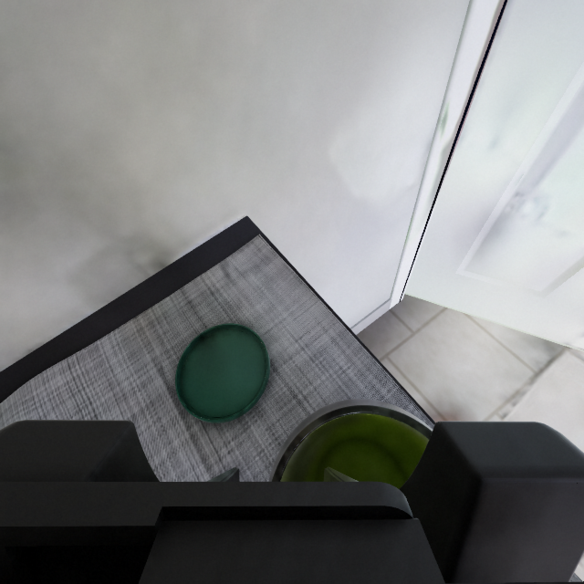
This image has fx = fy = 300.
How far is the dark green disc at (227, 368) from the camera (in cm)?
25.7
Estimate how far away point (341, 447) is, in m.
0.219
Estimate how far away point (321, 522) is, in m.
0.033
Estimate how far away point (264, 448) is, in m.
0.237
